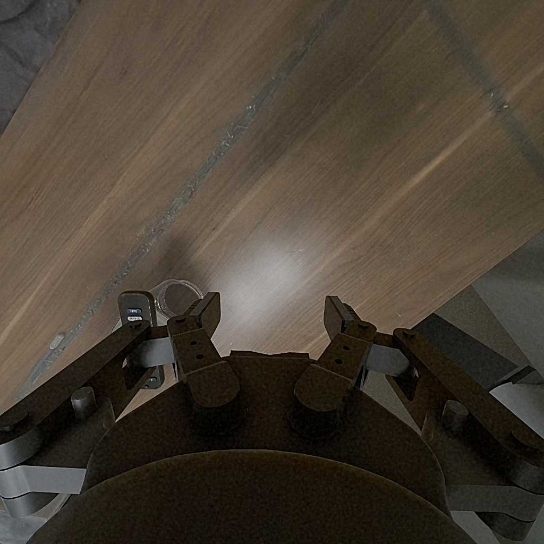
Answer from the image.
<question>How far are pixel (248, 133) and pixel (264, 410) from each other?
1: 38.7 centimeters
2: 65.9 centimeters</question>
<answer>1</answer>
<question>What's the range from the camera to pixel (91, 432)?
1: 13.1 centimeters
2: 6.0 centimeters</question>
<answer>2</answer>
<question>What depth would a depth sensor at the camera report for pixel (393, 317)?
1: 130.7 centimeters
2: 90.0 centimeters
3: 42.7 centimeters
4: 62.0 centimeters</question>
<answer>3</answer>
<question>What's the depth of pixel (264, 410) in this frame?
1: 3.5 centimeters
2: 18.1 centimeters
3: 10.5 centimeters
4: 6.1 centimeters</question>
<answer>4</answer>
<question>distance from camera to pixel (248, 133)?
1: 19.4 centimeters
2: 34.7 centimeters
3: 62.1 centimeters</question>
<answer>2</answer>
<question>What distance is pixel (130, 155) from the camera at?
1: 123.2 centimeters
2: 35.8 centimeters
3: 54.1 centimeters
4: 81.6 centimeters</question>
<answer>2</answer>
